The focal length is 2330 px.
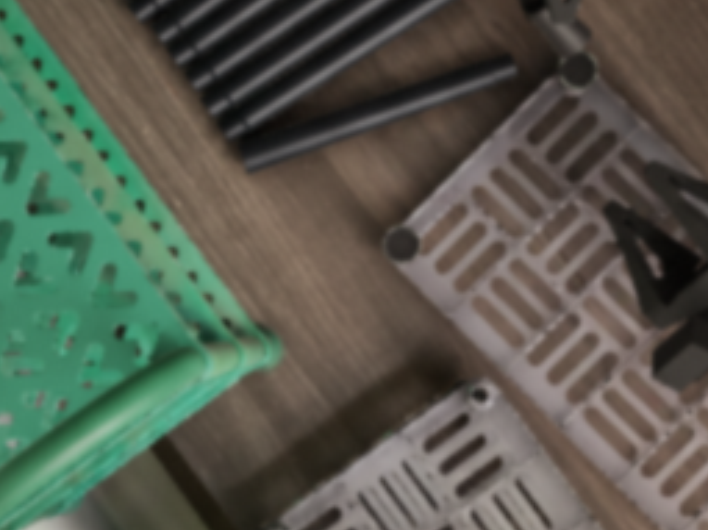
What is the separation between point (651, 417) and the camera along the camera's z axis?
5.612 feet

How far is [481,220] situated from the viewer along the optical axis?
1.719m

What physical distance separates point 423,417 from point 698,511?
0.695 feet

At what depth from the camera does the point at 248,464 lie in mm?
1719

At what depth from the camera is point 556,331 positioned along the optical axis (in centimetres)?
171.8

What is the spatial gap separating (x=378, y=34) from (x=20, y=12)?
262 millimetres

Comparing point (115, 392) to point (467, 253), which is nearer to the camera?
point (115, 392)

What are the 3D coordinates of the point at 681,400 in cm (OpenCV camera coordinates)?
(23.7, 9.8, 171.4)

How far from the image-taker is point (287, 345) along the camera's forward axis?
172.2 cm

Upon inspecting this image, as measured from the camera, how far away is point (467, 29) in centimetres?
172.9

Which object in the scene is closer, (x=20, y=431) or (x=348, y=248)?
(x=20, y=431)

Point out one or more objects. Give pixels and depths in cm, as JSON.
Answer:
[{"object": "long black rod", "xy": [234, 126], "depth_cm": 171.0}, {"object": "green plastic shelf rack", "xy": [120, 400], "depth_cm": 121.2}, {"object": "gray perforated shelf panel", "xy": [534, 387], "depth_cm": 171.3}]

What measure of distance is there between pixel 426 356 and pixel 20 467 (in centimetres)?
57.2

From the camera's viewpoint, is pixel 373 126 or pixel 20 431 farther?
pixel 373 126

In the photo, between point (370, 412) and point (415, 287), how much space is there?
9.7cm

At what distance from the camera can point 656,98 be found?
1.723 meters

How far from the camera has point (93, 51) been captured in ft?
5.692

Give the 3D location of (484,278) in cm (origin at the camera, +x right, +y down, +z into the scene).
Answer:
(9.5, 1.0, 171.4)
